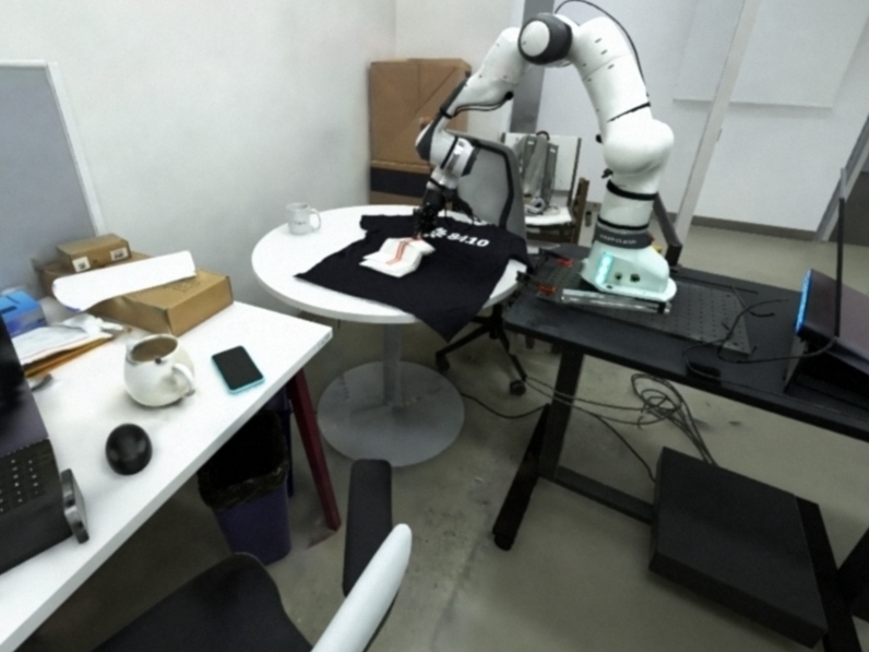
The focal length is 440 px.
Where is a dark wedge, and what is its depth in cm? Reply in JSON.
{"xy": [845, 317], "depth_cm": 86.8}
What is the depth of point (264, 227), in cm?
192.4
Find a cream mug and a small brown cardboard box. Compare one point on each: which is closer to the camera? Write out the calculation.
Cream mug: at (157, 383), depth ≈ 76.0 cm
Small brown cardboard box: at (96, 255), depth ≈ 110.6 cm
Compare the depths: 76.0 < 110.6
Closer: cream mug
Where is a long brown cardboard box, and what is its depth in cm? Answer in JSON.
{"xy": [146, 305], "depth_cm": 96.7}
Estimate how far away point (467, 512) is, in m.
1.424
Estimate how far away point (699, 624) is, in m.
1.159
